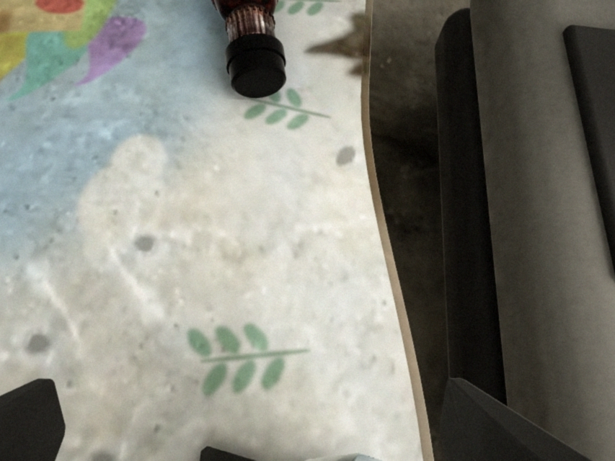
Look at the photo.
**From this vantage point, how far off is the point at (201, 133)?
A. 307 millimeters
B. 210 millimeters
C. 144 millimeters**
B.

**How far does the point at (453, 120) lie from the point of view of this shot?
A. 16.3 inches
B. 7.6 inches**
A.

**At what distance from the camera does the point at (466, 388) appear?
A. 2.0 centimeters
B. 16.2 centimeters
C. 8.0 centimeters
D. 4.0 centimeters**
C.

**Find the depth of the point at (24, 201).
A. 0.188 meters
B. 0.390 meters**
A.

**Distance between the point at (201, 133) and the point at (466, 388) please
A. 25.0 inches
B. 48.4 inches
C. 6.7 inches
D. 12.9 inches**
C.

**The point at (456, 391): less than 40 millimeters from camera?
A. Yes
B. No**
B.

